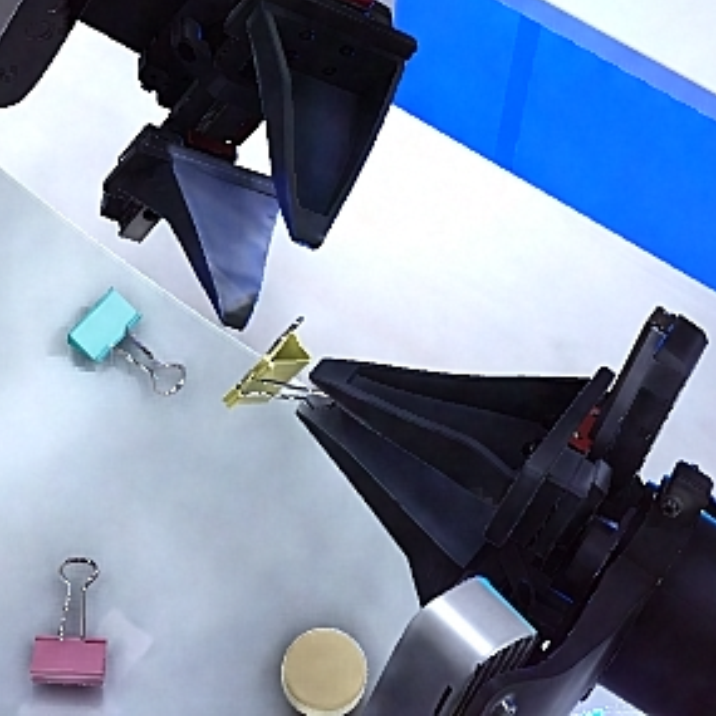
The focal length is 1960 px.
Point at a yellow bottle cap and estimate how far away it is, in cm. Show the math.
Pixel: (320, 661)
Edge pixels: (282, 672), (366, 672)
Apparent span = 366 - 282 = 84 px
Physical span ≈ 3.0 cm
Depth = focal length · physical span / apparent span = 1960 · 3.0 / 84 = 70.0 cm
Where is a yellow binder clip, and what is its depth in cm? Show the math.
Pixel: (270, 375)
Edge pixels: (223, 398), (305, 366)
Apparent span = √((305 - 223)² + (398 - 366)²) = 88 px
Physical span ≈ 2.6 cm
Depth = focal length · physical span / apparent span = 1960 · 2.6 / 88 = 57.9 cm
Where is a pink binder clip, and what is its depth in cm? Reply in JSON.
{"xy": [71, 661], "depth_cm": 69.5}
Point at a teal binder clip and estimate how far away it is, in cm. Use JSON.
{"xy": [104, 335], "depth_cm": 75.4}
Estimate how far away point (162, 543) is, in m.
0.726
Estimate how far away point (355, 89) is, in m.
0.635
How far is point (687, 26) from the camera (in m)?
0.889
